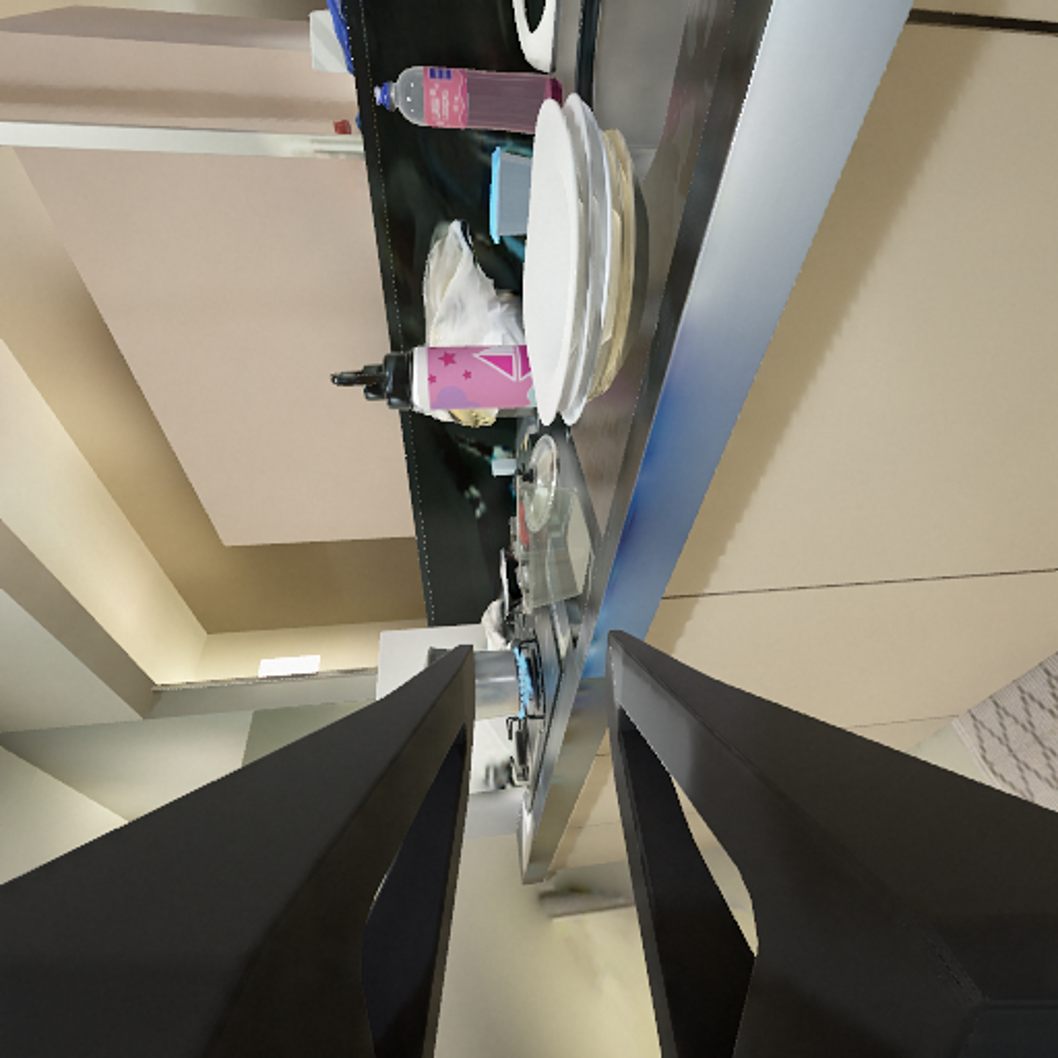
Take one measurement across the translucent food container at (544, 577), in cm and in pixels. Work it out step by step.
Actual span ≈ 14.5 cm
Edge pixels: (553, 486), (553, 601)
Span in the image = 601 - 486 = 115 px
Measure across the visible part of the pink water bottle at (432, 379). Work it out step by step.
Actual span ≈ 6.8 cm
Edge pixels: (431, 347), (434, 411)
Span in the image = √((434 - 431)² + (411 - 347)²) = 64 px
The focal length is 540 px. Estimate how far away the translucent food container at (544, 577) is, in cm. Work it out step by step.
Distance from the camera = focal length · actual span / span in the image = 540 · 14.5 / 115 = 68.1 cm
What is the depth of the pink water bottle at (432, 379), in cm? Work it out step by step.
Distance from the camera = focal length · actual span / span in the image = 540 · 6.8 / 64 = 57.4 cm
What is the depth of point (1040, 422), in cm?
46.7
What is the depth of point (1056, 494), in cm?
54.8
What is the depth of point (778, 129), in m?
0.253
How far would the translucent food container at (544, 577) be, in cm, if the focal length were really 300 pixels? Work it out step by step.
Distance from the camera = focal length · actual span / span in the image = 300 · 14.5 / 115 = 37.8 cm
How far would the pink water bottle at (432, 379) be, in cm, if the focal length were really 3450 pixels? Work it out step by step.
Distance from the camera = focal length · actual span / span in the image = 3450 · 6.8 / 64 = 366.6 cm
